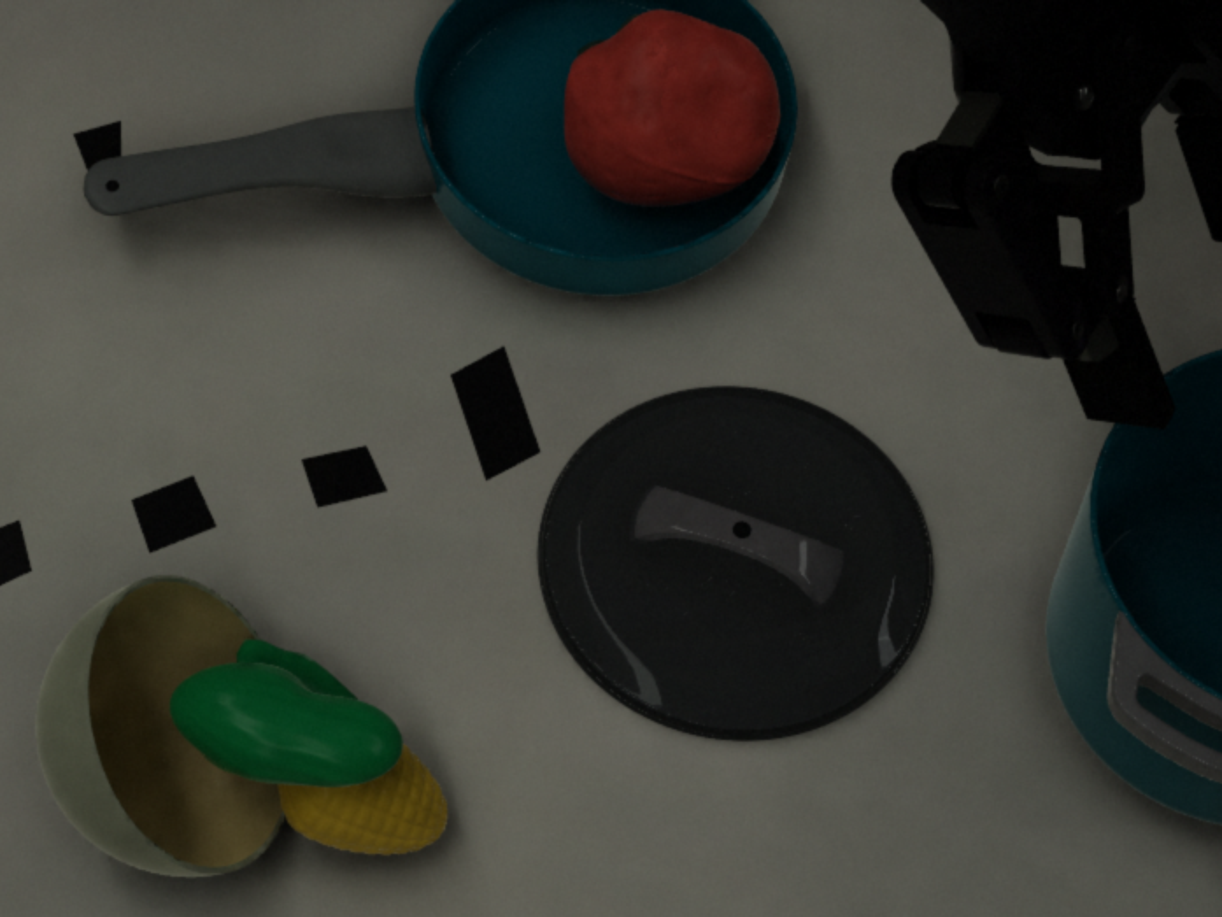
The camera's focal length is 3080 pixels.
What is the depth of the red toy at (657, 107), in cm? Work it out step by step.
Physical size ≈ 6.3 cm
Endpoints: (564, 107), (780, 107)
Apparent size = 780 - 564 = 216 px
Depth = focal length * physical size / apparent size = 3080 * 6.3 / 216 = 89.8 cm
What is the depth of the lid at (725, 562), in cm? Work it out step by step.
Physical size ≈ 11.2 cm
Endpoints: (538, 543), (932, 583)
Apparent size = sqrt((932 - 538)^2 + (583 - 543)^2) = 396 px
Depth = focal length * physical size / apparent size = 3080 * 11.2 / 396 = 87.1 cm
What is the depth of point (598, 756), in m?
0.848
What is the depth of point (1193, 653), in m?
0.865
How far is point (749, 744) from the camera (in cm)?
85.1
